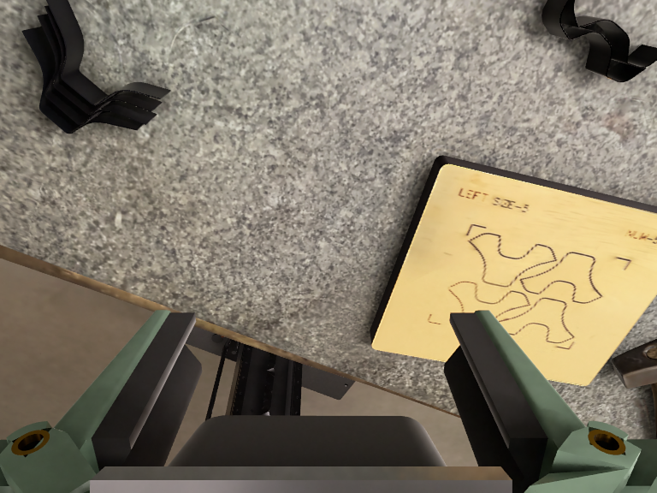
**Question:** Between the surface at (258, 455) and the bent black strip at pixel (596, 64), which is nearer the lens?
**Answer:** the surface at (258, 455)

**Question:** At what distance from the camera does the surface at (251, 196) appear?
**Answer:** 0.331 m

**Question:** Find the depth of the surface at (334, 229).
**Answer:** 0.346 m

**Question:** Can you estimate how far the bent black strip at pixel (596, 64) is from the surface at (622, 182)?
**Answer:** 0.096 m

**Question:** is the surface at (302, 269) further away than 0.1 m from cam
**Answer:** yes

**Question:** If I'm looking through this camera, how far away is the surface at (199, 240)?
**Answer:** 0.349 m

**Question:** distance from camera to the surface at (8, 89)?
**Answer:** 0.290 m

**Question:** What depth would a depth sensor at the camera report for the surface at (622, 182)?
**Answer:** 0.330 m

